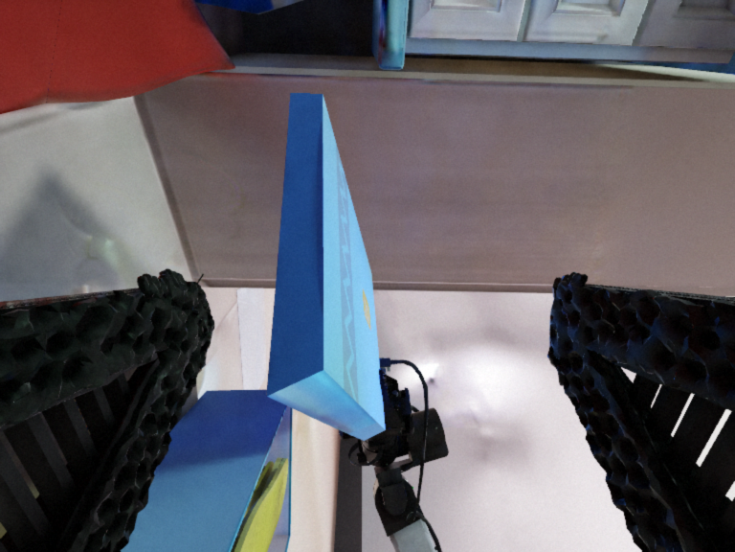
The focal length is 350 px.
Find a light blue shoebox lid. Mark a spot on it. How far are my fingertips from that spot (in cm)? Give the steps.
Where the fingertips would meet: at (377, 308), depth ≈ 8.3 cm
Light blue shoebox lid: at (345, 379), depth ≈ 21.1 cm
Forward = object depth - fingertip depth = 21.1 - 8.3 = 12.8 cm
Right of the fingertips ≈ -1.6 cm
Down from the fingertips ≈ 5.5 cm
Straight-line distance = sqrt(forward^2 + right^2 + down^2) = sqrt(12.8^2 + (-1.6)^2 + 5.5^2) = 14.0 cm
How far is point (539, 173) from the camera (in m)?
0.506
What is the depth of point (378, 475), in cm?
49.8
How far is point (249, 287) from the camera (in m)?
0.622
